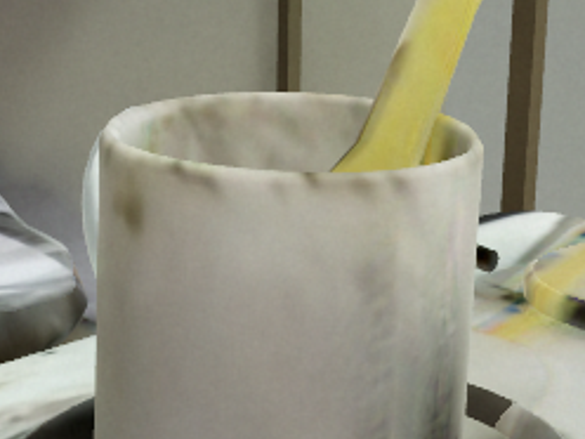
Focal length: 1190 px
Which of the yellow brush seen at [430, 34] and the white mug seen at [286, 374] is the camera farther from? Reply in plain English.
Of the yellow brush seen at [430, 34] and the white mug seen at [286, 374], the one farther from the camera is the yellow brush.
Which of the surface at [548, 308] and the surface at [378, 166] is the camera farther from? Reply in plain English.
Of the surface at [548, 308] and the surface at [378, 166], the one farther from the camera is the surface at [548, 308].
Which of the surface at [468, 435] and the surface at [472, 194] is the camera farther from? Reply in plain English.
Of the surface at [468, 435] and the surface at [472, 194], the one farther from the camera is the surface at [468, 435].
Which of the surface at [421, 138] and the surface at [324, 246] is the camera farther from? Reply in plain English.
Of the surface at [421, 138] and the surface at [324, 246], the one farther from the camera is the surface at [421, 138].
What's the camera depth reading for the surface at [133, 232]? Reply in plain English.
In this image, the depth of the surface at [133, 232] is roughly 225 mm.
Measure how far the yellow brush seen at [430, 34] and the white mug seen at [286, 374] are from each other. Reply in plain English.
The yellow brush seen at [430, 34] and the white mug seen at [286, 374] sit about 87 mm from each other.
